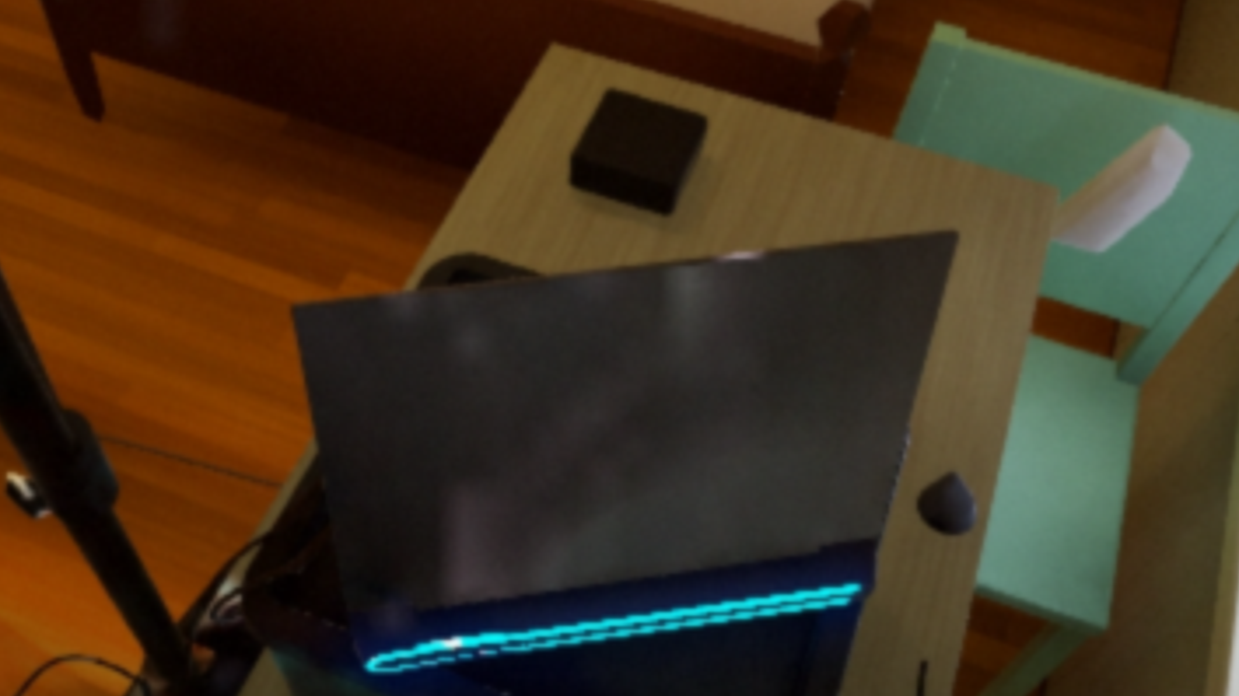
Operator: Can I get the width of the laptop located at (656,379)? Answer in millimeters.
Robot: 348 mm
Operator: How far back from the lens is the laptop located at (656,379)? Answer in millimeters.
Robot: 652 mm
